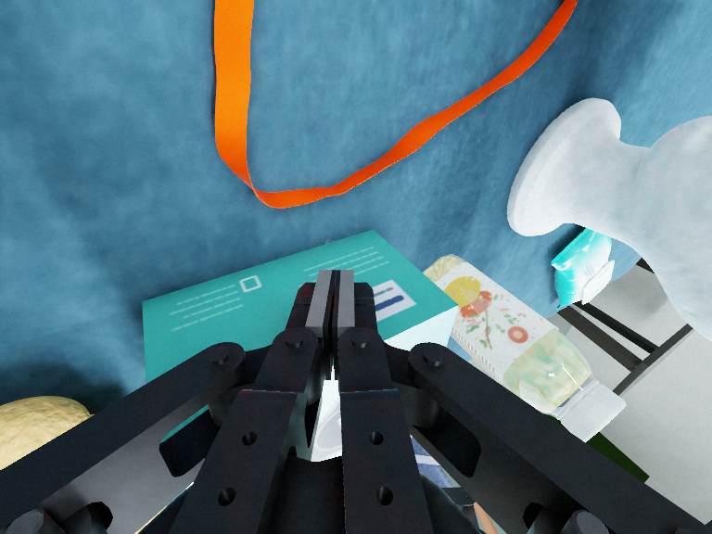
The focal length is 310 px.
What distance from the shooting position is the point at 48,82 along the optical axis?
118 millimetres

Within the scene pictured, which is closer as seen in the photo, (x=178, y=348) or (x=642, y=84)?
(x=178, y=348)

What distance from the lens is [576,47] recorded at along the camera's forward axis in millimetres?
247

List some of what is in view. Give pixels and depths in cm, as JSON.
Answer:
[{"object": "orange lanyard", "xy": [231, 82], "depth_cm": 14.2}]

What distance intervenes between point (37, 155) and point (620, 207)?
0.370 metres

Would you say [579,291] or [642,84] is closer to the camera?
[642,84]

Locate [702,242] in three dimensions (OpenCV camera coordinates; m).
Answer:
(0.217, -0.015, 0.195)

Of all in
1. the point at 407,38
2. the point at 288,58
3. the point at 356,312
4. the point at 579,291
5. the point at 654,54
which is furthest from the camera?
the point at 579,291

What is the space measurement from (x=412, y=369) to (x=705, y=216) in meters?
0.237

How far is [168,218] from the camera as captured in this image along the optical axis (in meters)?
0.165

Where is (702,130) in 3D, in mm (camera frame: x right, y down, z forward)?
(213, -84, 192)

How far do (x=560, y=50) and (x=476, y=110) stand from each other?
0.282 feet

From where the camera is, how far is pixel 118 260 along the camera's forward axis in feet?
0.541

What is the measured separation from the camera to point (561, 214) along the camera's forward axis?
1.023 feet

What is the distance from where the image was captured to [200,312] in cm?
17.6

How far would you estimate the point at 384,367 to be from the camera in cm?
7.5

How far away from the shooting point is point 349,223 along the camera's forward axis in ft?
0.756

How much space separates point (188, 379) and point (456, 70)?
0.751 feet
